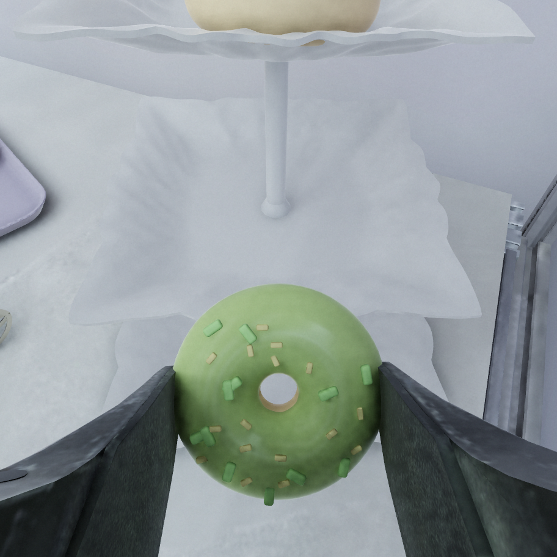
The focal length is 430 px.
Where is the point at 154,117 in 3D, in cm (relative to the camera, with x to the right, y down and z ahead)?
(-8.8, -11.4, 30.9)

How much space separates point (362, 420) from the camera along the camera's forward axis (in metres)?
0.129

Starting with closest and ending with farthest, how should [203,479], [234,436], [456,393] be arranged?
1. [234,436]
2. [203,479]
3. [456,393]

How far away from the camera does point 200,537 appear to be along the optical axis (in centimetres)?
27.3

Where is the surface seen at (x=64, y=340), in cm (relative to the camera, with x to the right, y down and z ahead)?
(-17.6, 5.1, 36.0)

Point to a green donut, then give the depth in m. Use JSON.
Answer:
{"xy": [288, 331], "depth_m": 0.127}

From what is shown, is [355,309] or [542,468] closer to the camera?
[542,468]

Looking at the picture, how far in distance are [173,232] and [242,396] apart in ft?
0.501

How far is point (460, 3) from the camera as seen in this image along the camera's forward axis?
0.489 feet

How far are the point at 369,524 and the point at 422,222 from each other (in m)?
0.195

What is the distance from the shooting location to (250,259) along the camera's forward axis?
0.822 ft

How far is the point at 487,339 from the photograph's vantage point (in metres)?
0.362

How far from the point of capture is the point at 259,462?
0.128 meters

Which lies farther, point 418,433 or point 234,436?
point 234,436

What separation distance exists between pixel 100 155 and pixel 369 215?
37.4 centimetres

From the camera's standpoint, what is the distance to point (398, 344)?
1.115 feet

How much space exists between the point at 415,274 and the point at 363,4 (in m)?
0.137

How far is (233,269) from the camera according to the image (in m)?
0.246
